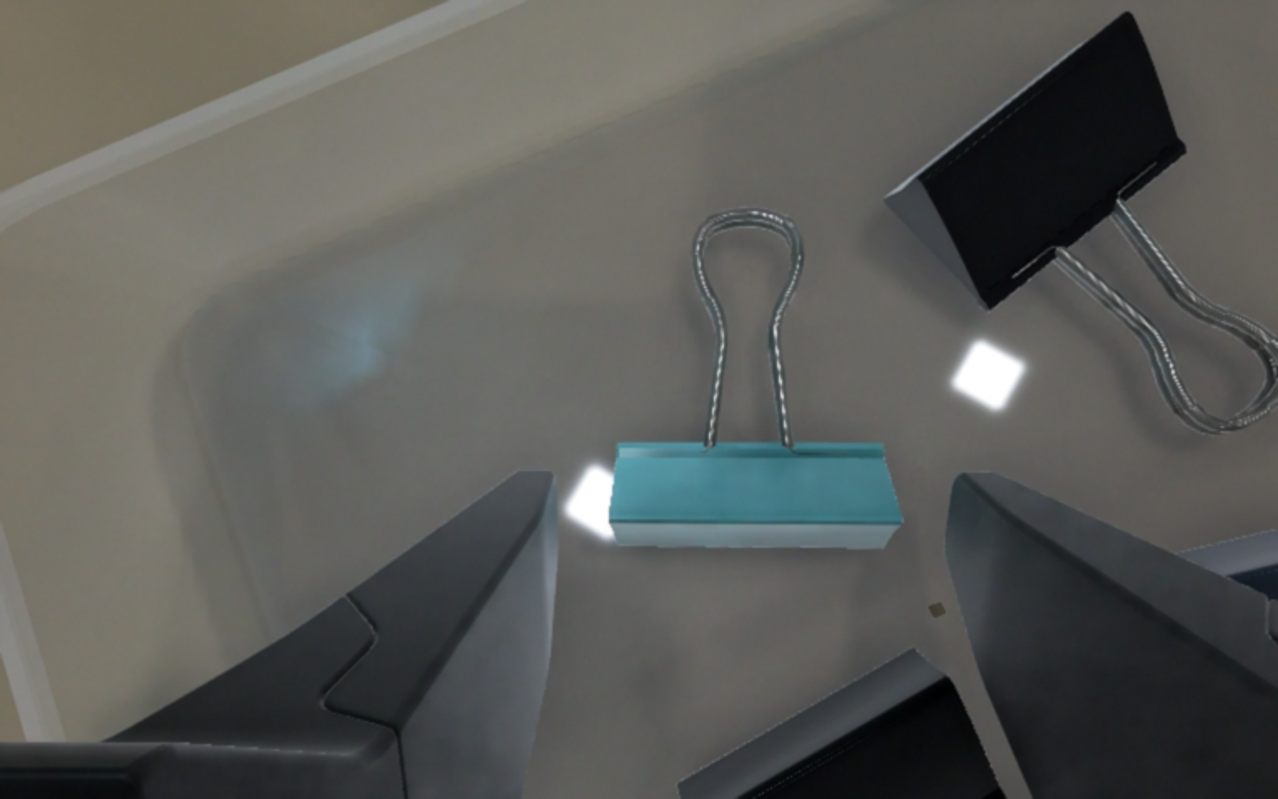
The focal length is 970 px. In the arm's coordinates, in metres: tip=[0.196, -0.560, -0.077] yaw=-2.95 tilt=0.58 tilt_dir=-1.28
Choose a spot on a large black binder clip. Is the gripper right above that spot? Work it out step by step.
Large black binder clip: at (1072, 132)
Where the gripper would land: (746, 520)
Error right in the picture ≈ 0.038 m
Error up in the picture ≈ 0.046 m
Picture right, in the arm's axes = (cos(yaw), sin(yaw)) = (cos(-2.95), sin(-2.95)) = (-0.982, -0.190)
Picture up, in the arm's axes = (-sin(yaw), cos(yaw)) = (0.190, -0.982)
Move = error right × picture right + error up × picture up = 0.038 × (-0.982, -0.190) + 0.046 × (0.190, -0.982) = (-0.029, -0.052) m
New position = tip + move = (0.196, -0.560) + (-0.029, -0.052) = (0.167, -0.612) m
Length of the move = √((-0.029)² + (-0.052)²) = 0.060 m
Lined up (within 0.02 m)? 0.060 ≥ 0.02, so no
